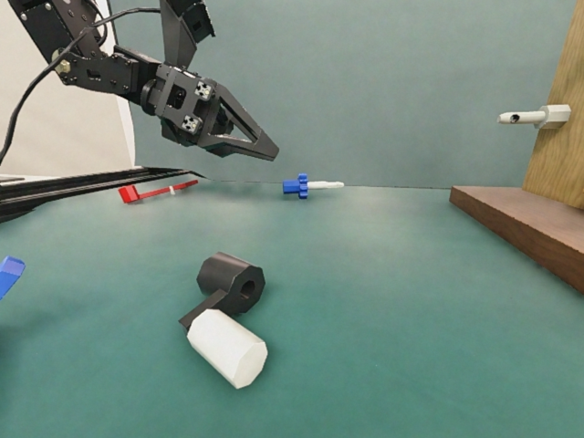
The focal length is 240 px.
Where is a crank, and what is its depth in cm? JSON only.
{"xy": [217, 276], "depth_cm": 10.6}
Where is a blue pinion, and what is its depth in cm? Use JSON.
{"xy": [288, 188], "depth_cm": 30.8}
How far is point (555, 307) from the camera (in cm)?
11.1
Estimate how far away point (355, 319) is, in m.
0.106
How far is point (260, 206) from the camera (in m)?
0.289
